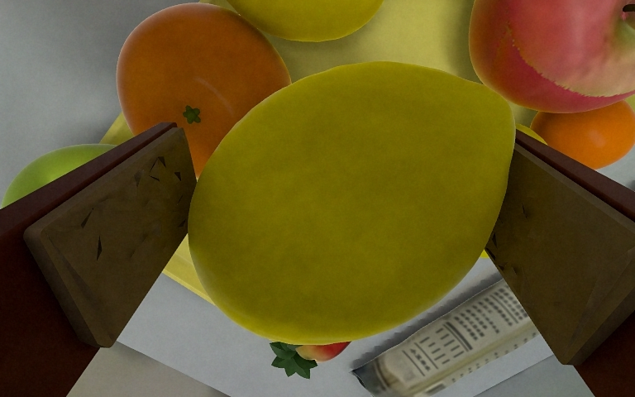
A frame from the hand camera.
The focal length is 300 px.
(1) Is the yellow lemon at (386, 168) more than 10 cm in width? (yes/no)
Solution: No.
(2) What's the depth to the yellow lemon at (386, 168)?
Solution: 4.2 cm.
